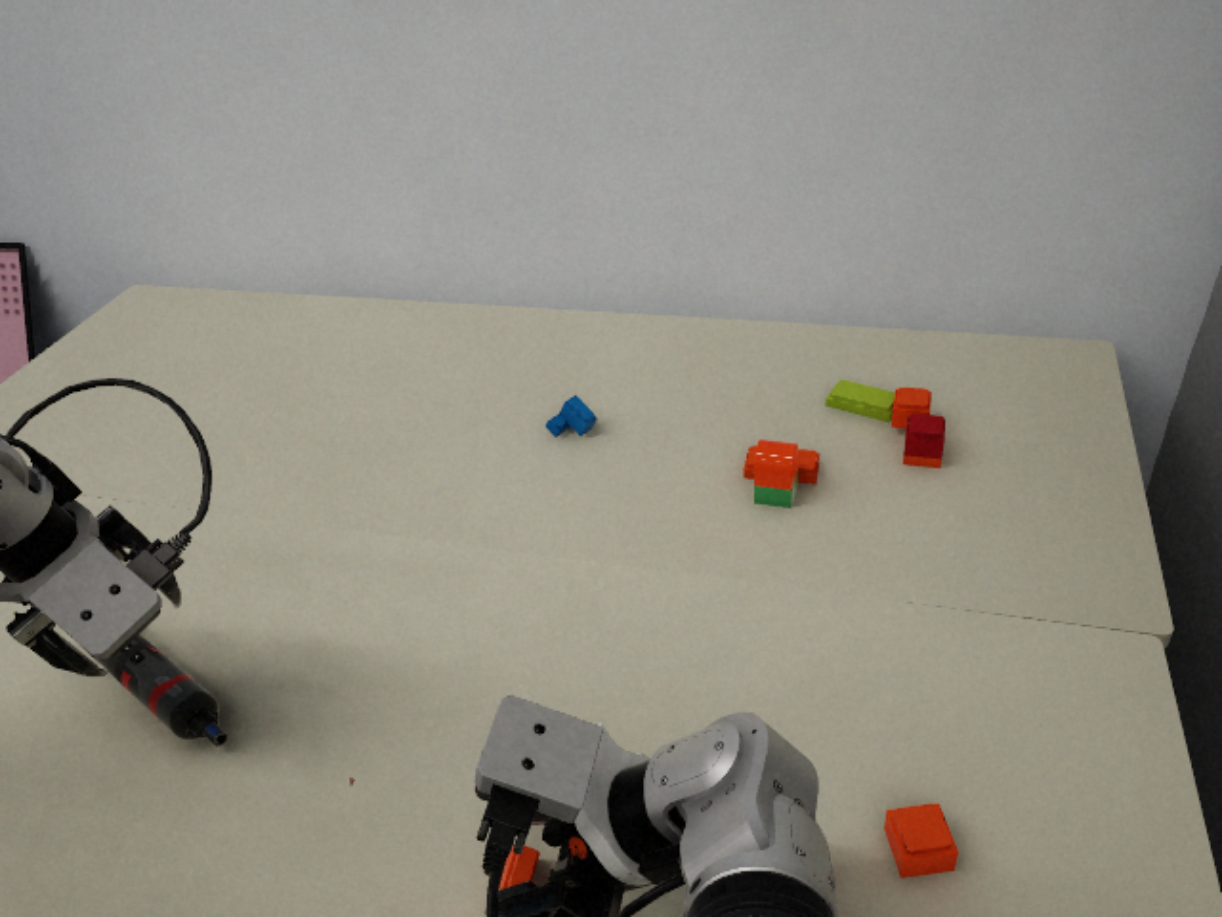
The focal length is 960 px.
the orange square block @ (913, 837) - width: 37 mm
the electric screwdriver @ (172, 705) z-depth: 662 mm
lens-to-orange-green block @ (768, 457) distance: 780 mm
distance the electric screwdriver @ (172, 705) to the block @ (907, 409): 628 mm
